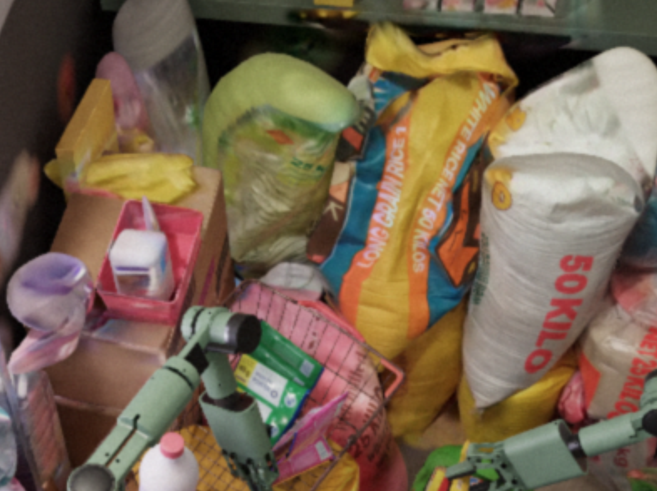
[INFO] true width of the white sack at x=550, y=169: 0.24 metres
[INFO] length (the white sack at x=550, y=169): 0.60 metres
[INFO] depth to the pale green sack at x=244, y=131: 2.25 metres
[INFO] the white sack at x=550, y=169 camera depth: 2.11 metres
